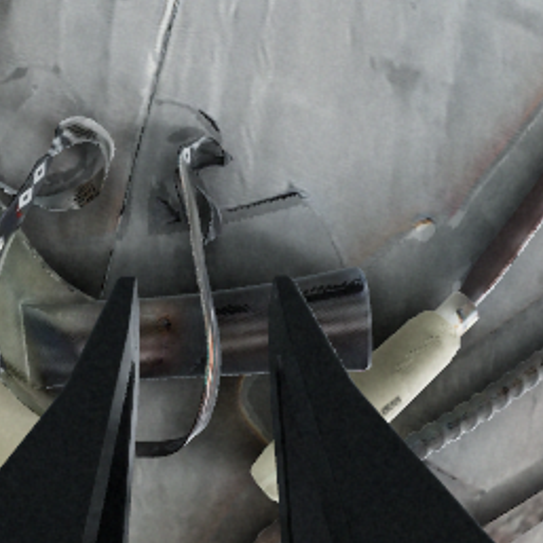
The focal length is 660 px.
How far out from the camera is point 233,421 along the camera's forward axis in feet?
0.744

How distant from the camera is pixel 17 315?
0.201 m

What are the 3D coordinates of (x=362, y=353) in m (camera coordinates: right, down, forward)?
(0.028, 0.026, 0.203)

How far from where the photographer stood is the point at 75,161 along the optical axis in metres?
0.213

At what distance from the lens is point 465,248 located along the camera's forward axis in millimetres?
233

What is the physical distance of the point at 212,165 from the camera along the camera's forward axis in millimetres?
210

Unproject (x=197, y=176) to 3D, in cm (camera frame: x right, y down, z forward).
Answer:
(-2.5, -3.2, 21.8)

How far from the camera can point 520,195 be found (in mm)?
234

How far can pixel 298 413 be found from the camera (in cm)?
10.3

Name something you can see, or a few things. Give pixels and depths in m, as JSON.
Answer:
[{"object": "file", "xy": [421, 341], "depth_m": 0.213}]

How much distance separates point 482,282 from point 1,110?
178mm

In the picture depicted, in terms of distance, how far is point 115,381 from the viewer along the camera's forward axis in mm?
95

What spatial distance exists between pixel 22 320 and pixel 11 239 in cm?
2.7

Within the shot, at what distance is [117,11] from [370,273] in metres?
0.128

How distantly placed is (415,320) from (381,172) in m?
0.052
